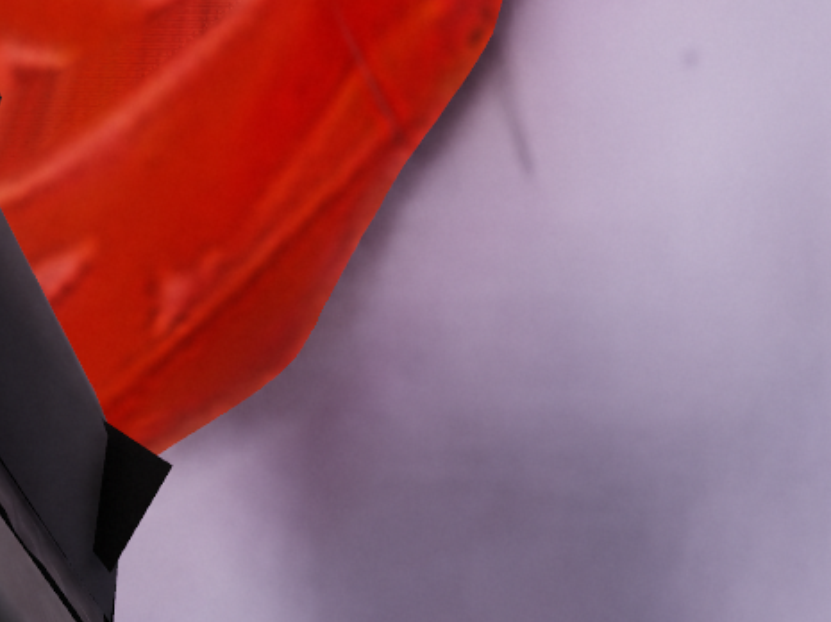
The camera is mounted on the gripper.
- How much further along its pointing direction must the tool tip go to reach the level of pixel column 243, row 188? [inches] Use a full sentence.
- Counting only the direction the gripper points, pixel column 243, row 188 is ahead of the jaw tips by 1.8 inches.
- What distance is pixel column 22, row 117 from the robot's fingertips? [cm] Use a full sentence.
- Measured from the fingertips, pixel column 22, row 117 is 11.7 centimeters away.
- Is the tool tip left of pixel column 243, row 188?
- no
